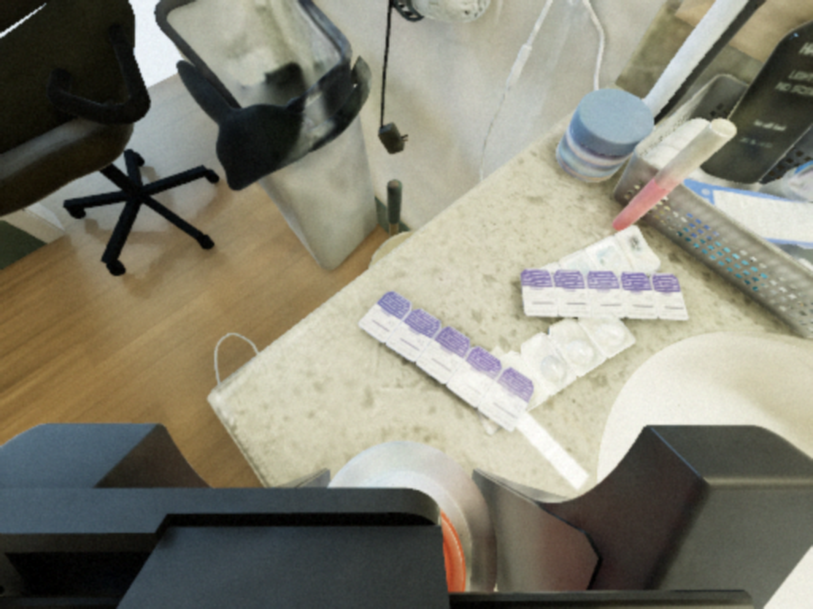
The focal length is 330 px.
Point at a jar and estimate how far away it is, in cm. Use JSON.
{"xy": [588, 159], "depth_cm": 32.3}
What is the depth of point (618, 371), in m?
0.277
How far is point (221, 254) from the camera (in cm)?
132.1
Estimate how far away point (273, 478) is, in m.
0.247
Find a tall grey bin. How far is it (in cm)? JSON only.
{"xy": [254, 89], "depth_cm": 92.7}
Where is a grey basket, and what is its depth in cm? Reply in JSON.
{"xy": [680, 197], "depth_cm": 28.2}
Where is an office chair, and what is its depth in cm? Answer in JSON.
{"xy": [46, 138], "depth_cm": 86.8}
